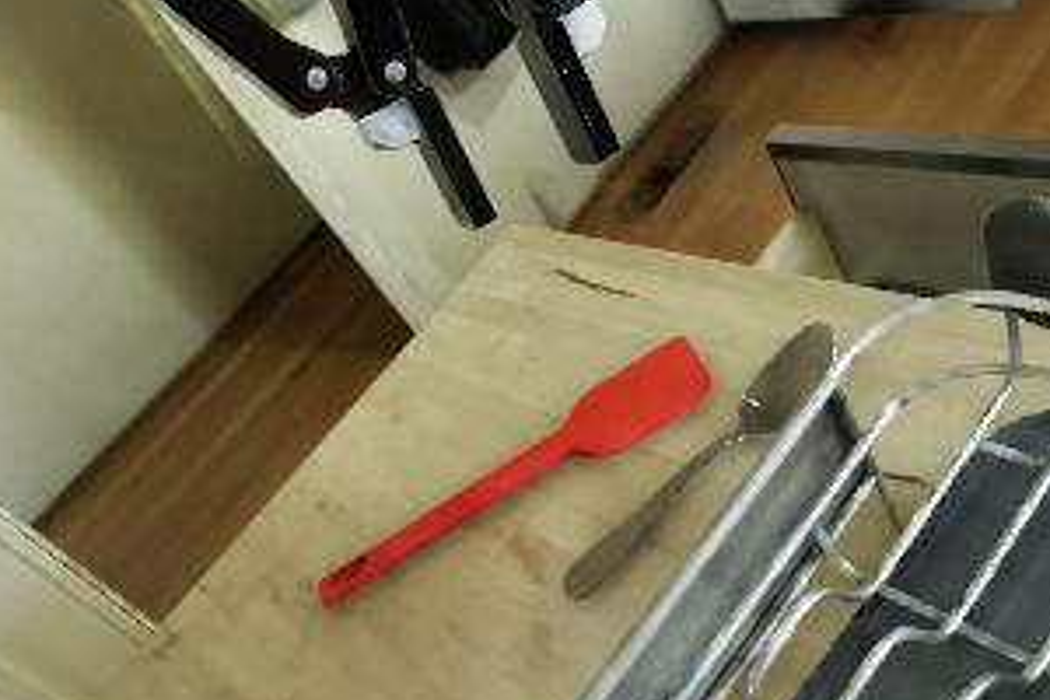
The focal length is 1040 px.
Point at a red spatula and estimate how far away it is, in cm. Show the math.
Pixel: (600, 411)
Edges: (322, 598), (702, 360)
Apparent span = sqrt((702 - 322)^2 + (598 - 360)^2) = 448 px
True span ≈ 25.8 cm
Depth = focal length * true span / apparent span = 1040 * 25.8 / 448 = 59.9 cm
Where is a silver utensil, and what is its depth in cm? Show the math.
Pixel: (778, 372)
Edges: (574, 601), (832, 333)
Apparent span = sqrt((832 - 574)^2 + (601 - 333)^2) = 372 px
True span ≈ 18.7 cm
Depth = focal length * true span / apparent span = 1040 * 18.7 / 372 = 52.3 cm
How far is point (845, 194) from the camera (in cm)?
75.0
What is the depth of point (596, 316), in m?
0.668
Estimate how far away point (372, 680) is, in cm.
55.4
